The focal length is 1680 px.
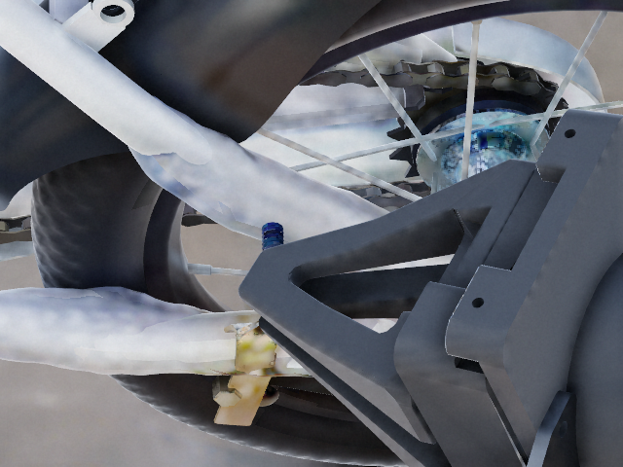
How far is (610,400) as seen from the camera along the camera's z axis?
0.338 metres

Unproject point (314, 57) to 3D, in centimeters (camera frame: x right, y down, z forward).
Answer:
(0.1, -5.1, 48.8)

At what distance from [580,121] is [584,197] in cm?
2.0

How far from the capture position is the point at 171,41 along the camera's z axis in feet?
1.616

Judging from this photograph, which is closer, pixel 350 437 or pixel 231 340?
pixel 231 340

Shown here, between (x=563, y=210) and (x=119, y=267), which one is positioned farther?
(x=119, y=267)

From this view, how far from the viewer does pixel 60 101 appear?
51.8cm

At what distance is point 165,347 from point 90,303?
1.22 inches

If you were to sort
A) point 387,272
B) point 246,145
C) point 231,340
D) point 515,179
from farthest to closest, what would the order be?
point 246,145 → point 231,340 → point 387,272 → point 515,179

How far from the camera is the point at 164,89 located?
50.1 cm

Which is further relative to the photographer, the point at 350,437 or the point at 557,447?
the point at 350,437

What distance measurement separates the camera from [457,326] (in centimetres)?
32.5

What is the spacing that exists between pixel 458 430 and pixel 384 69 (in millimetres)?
284

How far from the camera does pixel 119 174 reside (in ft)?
1.802

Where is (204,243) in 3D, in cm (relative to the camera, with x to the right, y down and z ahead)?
(-5.3, 0.5, 83.6)

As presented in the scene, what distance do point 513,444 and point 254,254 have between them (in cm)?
49.4

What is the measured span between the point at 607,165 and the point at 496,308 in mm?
42

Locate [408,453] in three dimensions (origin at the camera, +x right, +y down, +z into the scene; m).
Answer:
(0.022, 0.051, 0.386)

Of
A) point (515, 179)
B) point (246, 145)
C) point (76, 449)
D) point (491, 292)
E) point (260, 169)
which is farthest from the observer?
point (76, 449)

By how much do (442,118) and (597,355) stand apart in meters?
0.298

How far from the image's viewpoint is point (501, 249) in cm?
36.4

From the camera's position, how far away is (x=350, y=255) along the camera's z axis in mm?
403

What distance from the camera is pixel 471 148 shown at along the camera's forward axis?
24.86 inches
